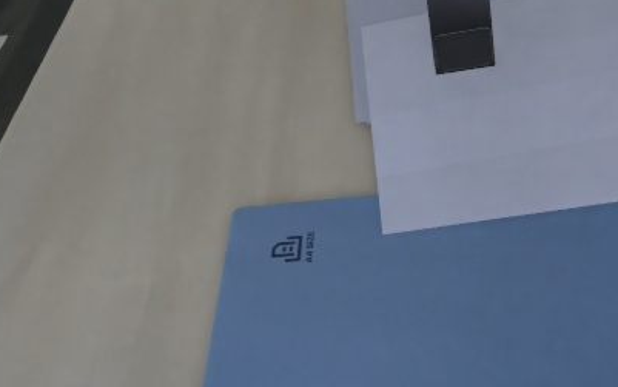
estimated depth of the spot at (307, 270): 16.4 inches
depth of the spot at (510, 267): 15.2 inches
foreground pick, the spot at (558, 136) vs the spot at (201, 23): The spot at (558, 136)
